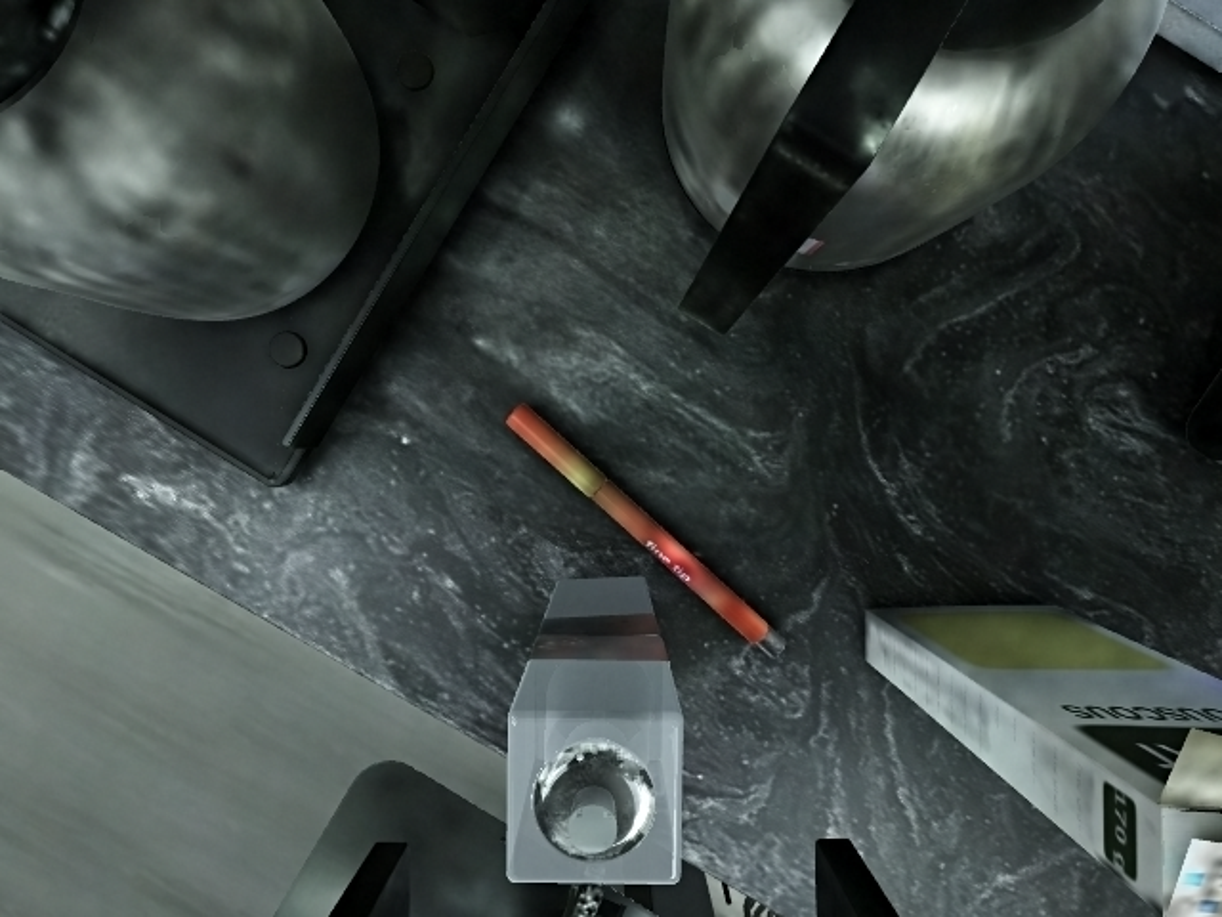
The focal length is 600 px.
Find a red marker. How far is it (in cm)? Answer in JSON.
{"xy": [697, 577], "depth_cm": 29.0}
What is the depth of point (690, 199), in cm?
29.3
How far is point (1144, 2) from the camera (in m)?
0.18
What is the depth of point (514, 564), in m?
0.30
